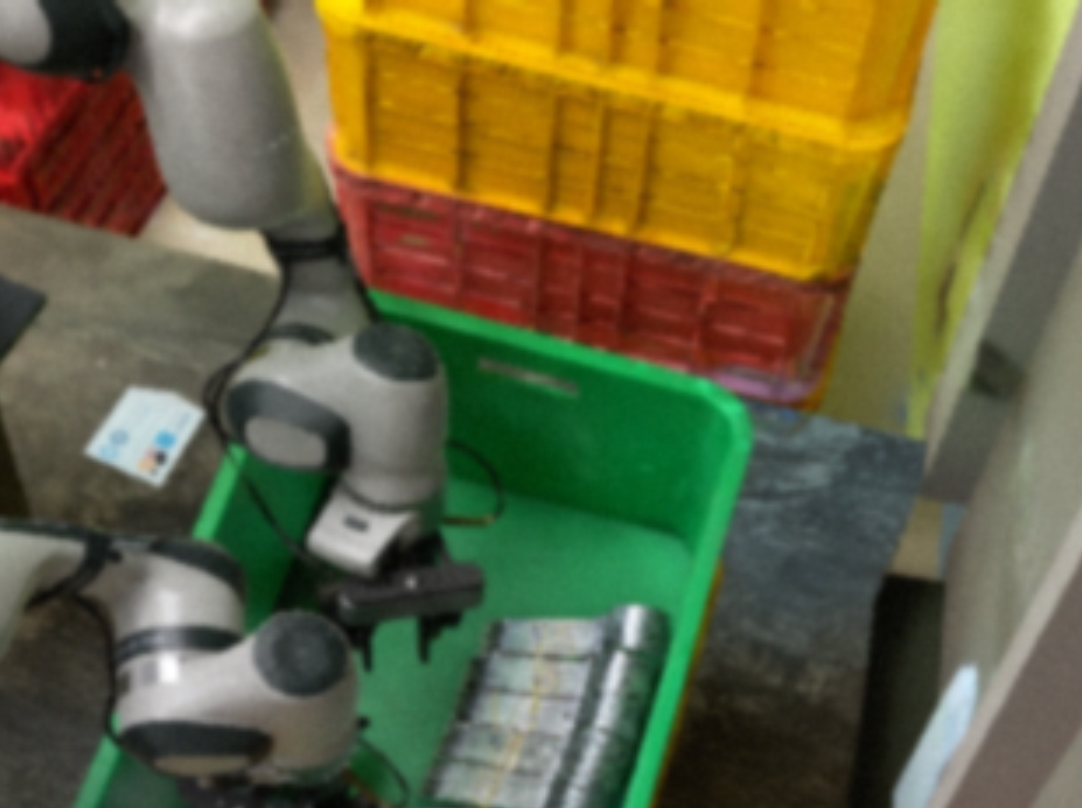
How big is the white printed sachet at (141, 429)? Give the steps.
True size ~ 9.6 cm
Endpoints: (112, 412), (180, 454)
Size in the image = sqrt((180 - 112)**2 + (454 - 412)**2) = 80 px
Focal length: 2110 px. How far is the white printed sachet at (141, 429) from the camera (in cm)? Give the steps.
Depth = focal length * true size / size in the image = 2110 * 9.6 / 80 = 253.2 cm
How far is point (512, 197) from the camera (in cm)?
241.4
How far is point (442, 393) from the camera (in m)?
1.713
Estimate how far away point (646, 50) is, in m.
2.188
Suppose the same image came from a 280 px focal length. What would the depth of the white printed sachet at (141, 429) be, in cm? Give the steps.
Depth = focal length * true size / size in the image = 280 * 9.6 / 80 = 33.6 cm
